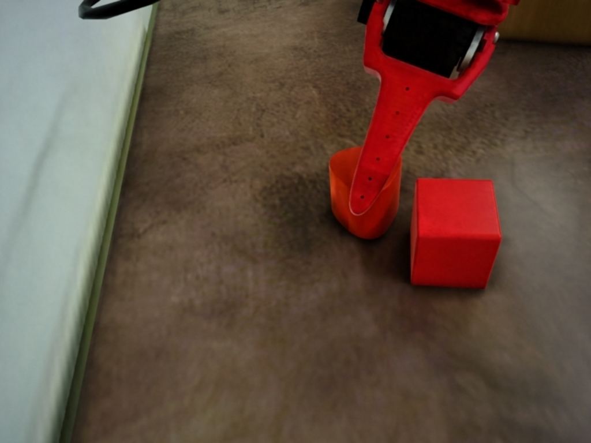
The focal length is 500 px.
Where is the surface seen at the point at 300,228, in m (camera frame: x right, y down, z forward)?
(0.003, 0.004, 0.283)

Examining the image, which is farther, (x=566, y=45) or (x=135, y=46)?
(x=135, y=46)

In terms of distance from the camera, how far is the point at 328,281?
257mm

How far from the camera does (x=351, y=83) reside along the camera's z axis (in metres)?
0.374

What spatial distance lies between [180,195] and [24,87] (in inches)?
3.97

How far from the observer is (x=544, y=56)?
14.72 inches

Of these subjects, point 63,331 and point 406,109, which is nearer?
point 406,109

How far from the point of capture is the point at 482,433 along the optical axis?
0.201 m

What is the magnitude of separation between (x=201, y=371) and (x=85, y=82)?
0.727 ft

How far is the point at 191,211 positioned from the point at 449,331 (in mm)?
159

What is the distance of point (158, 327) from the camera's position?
0.249 meters

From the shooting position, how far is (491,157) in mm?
307

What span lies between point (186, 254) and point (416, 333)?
12.9 centimetres

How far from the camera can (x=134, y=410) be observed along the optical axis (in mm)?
222

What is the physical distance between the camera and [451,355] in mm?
225

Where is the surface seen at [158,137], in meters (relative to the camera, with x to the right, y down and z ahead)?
(-0.096, -0.059, 0.353)

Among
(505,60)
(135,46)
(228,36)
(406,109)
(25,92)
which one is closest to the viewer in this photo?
(406,109)
